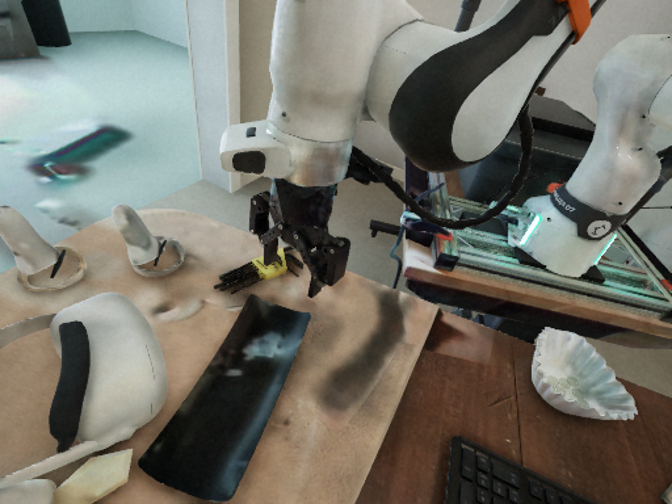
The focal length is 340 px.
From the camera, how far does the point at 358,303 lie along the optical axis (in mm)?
601

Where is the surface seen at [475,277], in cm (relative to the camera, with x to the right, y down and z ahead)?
(28.2, 5.2, 67.8)

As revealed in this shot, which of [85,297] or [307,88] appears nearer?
[307,88]

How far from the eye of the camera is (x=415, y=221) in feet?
2.229

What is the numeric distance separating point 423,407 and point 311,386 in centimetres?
16.3

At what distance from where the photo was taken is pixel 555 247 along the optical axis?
64.9 centimetres

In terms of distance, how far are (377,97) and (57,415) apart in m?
0.402

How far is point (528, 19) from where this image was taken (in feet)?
0.726

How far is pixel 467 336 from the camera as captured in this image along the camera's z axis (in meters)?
0.597

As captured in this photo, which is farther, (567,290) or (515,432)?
(567,290)

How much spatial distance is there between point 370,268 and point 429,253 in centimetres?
114.3

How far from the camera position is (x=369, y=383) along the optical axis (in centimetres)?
48.6

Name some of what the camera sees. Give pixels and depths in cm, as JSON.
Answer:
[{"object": "white vr headset", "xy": [129, 366], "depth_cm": 35.3}, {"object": "curved black tray", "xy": [188, 453], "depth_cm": 36.6}, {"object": "white vr controller", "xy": [142, 240], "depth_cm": 52.5}]

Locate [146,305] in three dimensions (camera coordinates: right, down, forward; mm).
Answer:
(-294, 82, 520)

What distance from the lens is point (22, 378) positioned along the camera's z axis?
16.12 inches

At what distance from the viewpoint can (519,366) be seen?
0.566 metres

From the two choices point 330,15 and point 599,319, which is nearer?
point 330,15

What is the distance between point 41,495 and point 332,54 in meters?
0.468
